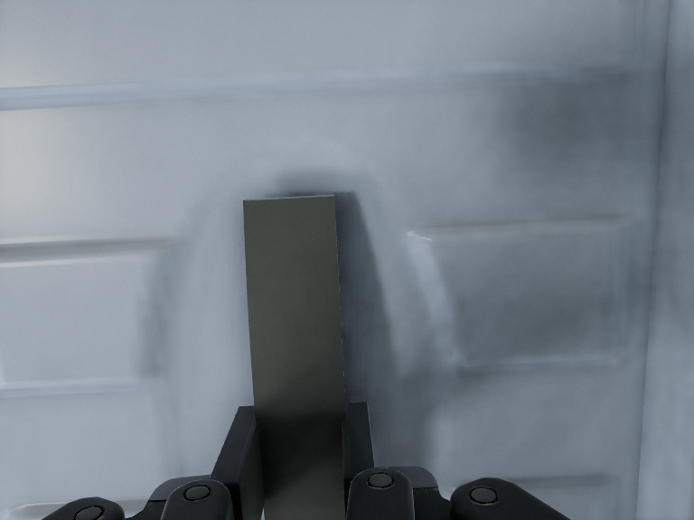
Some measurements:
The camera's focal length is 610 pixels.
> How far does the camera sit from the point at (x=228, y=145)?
Around 0.150m.
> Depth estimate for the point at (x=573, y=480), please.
0.172m, roughly.
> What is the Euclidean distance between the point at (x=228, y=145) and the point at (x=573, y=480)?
roughly 0.132m
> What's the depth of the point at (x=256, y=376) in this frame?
Depth: 0.146m.
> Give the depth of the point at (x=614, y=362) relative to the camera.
Maybe 0.165m.
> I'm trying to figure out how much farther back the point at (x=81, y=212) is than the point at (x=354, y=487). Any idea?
Roughly 0.041m.
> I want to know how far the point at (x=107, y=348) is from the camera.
The point at (x=107, y=348) sits about 0.159m away.
